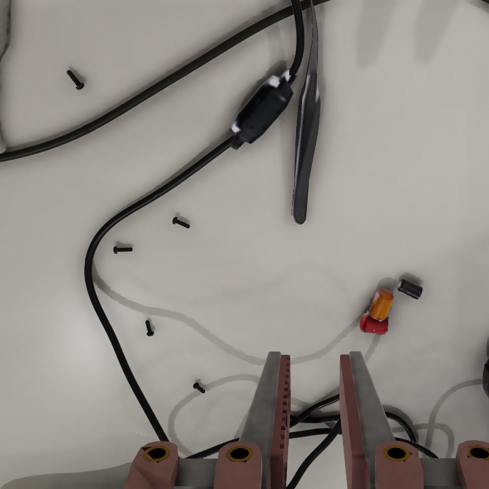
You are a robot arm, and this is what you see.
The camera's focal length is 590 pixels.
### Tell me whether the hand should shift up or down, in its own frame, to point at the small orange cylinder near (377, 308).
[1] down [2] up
[1]

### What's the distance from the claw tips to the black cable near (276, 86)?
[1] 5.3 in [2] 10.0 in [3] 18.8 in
[1]

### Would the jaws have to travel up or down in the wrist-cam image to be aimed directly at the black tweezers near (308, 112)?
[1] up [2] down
[1]

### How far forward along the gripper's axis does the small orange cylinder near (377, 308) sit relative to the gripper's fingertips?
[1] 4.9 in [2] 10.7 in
[1]

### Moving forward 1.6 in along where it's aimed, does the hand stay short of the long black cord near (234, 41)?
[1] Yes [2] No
[1]

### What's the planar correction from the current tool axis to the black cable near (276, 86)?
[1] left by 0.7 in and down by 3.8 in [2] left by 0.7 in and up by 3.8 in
[2]

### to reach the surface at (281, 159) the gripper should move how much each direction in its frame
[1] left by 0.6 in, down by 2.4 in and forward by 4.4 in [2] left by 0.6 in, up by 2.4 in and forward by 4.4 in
[2]

